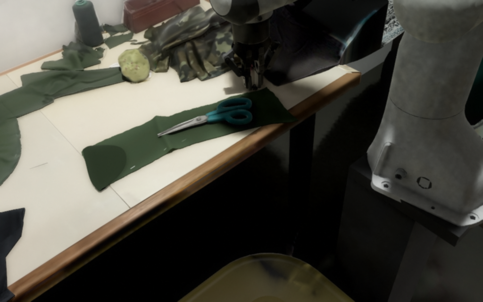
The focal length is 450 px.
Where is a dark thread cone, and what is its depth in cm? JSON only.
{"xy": [89, 28], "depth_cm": 112.6}
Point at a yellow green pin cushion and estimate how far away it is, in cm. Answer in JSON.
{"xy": [134, 59], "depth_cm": 103.0}
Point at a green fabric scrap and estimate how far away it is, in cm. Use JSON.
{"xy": [122, 29], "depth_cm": 121.2}
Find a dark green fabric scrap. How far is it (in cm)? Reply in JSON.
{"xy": [85, 54], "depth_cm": 111.5}
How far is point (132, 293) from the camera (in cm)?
146.8
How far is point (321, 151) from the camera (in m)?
1.911
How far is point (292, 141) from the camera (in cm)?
115.7
